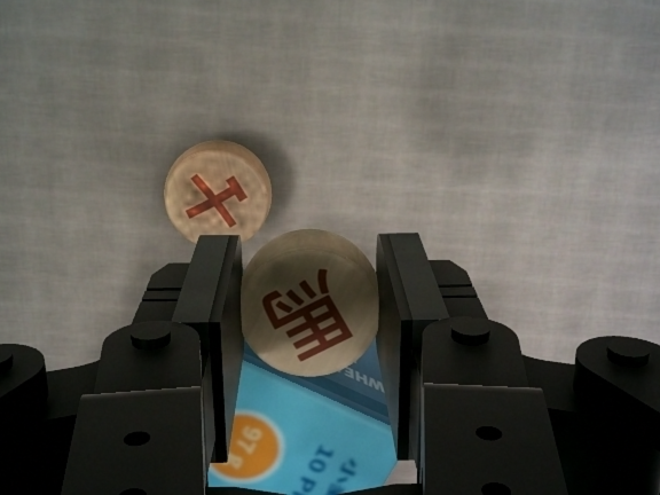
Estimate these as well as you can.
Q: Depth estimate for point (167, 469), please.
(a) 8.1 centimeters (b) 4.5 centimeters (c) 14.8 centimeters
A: a
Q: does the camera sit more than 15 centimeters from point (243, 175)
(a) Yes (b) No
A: a
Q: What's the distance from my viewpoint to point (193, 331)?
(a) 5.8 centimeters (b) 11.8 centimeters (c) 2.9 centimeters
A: b
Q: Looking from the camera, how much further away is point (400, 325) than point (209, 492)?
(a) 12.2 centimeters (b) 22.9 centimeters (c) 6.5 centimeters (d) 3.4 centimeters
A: d
